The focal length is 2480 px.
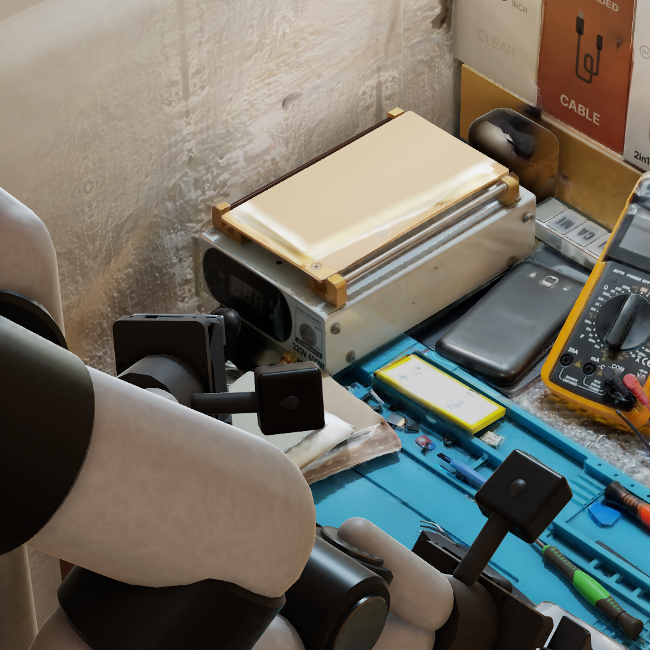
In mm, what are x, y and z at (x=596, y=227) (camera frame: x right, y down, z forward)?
(214, -77, 1959)

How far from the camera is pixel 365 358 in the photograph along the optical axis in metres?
1.852

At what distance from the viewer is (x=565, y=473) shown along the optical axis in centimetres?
176.5

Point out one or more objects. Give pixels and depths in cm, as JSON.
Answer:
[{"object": "yellow edged phone battery", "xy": [441, 398], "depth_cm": 180.7}, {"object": "dark grey phone", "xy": [531, 327], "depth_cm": 186.3}, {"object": "screen separator machine", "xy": [332, 229], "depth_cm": 184.3}]

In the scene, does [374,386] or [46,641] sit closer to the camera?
[46,641]

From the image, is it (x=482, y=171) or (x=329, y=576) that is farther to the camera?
(x=482, y=171)

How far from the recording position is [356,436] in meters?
1.763

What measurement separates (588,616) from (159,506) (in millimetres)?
663

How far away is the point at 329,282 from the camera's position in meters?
1.792

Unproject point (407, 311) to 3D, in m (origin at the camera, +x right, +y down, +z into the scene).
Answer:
(0.062, -0.010, 1.859)

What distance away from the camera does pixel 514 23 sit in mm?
1968

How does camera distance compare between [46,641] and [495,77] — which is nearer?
[46,641]

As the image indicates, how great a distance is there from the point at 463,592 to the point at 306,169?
1.776 feet

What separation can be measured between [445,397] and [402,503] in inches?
4.02

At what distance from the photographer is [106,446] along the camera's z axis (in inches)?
40.88

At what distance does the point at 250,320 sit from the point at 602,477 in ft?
0.987

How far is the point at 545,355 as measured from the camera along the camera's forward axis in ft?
6.093

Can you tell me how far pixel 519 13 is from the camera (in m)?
1.958
